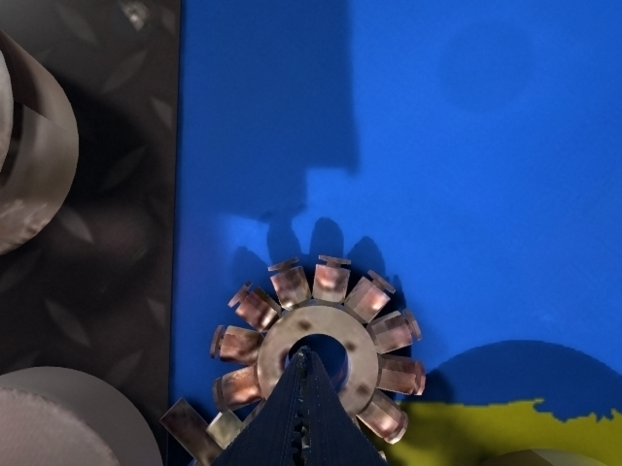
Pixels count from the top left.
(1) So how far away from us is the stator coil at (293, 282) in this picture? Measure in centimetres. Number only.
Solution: 12.9
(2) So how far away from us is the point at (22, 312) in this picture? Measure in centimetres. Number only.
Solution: 14.2
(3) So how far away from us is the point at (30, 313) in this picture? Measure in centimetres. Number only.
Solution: 14.2
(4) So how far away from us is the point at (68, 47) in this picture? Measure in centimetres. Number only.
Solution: 14.9
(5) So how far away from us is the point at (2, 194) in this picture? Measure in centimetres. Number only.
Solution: 11.2
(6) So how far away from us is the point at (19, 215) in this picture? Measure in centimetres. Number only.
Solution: 12.5
